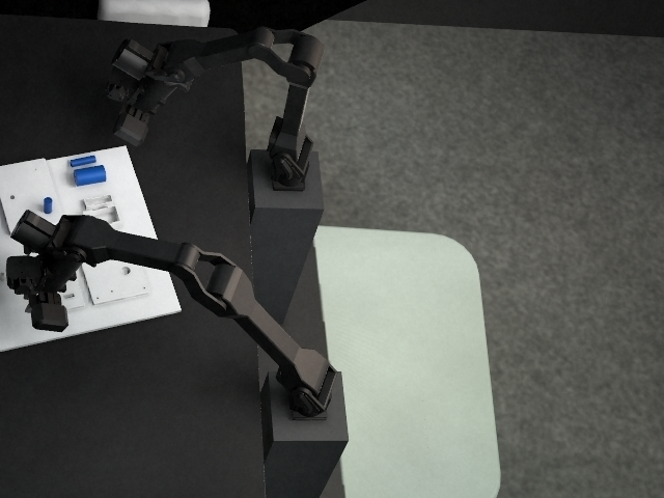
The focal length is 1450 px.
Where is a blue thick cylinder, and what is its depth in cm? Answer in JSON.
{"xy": [81, 175], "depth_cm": 280.9}
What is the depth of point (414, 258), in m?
3.479
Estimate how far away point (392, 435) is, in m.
3.231
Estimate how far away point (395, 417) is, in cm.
325.5
